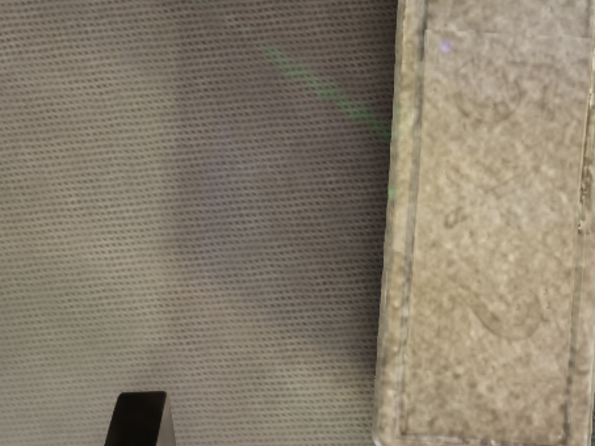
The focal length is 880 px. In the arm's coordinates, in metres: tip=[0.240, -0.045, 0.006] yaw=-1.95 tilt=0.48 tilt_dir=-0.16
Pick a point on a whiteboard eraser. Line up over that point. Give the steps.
Whiteboard eraser: pixel (473, 96)
Going straight down, the gripper lands at: (398, 300)
Error right in the image ≈ 0.017 m
Error up in the image ≈ 0.048 m
Image right, in the arm's axes = (cos(yaw), sin(yaw)) = (cos(-1.95), sin(-1.95)) = (-0.370, -0.929)
Image up, in the arm's axes = (-sin(yaw), cos(yaw)) = (0.929, -0.370)
Move = error right × image right + error up × image up = 0.017 × (-0.370, -0.929) + 0.048 × (0.929, -0.370) = (0.038, -0.034) m
Goal = tip + move = (0.240, -0.045) + (0.038, -0.034) = (0.278, -0.079) m
Length of the move = √(0.038² + (-0.034)²) = 0.051 m
Lined up to begin with (within 0.02 m)? 0.051 ≥ 0.02, so no
